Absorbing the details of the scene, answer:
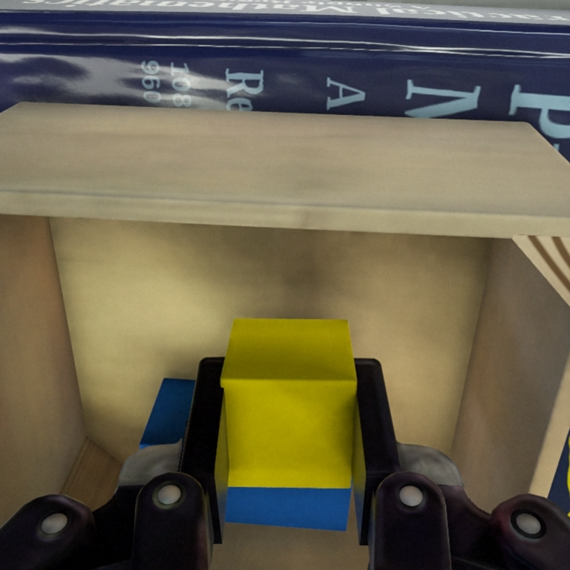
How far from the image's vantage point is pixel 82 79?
15.8 centimetres

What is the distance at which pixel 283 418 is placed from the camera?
141 millimetres

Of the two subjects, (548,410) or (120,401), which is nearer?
(548,410)

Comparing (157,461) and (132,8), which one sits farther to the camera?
(132,8)

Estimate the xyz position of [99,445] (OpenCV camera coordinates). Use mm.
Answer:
(-64, 55, 218)

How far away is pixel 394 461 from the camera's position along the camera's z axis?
0.121m

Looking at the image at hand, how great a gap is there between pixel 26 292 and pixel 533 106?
0.445 feet

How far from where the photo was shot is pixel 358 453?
0.437 ft

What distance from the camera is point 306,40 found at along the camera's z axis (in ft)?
0.495

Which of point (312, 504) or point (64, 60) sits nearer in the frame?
point (64, 60)

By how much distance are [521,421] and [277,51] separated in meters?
0.103

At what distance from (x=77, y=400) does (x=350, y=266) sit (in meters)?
0.099

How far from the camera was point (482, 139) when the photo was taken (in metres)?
0.143

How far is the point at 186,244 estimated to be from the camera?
0.178 m

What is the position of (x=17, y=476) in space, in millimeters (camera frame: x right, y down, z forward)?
(-69, 50, 164)

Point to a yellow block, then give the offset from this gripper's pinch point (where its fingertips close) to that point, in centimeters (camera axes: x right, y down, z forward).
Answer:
(306, 373), offset (0.4, -0.5, -1.6)

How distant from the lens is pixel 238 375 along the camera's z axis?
0.138 metres
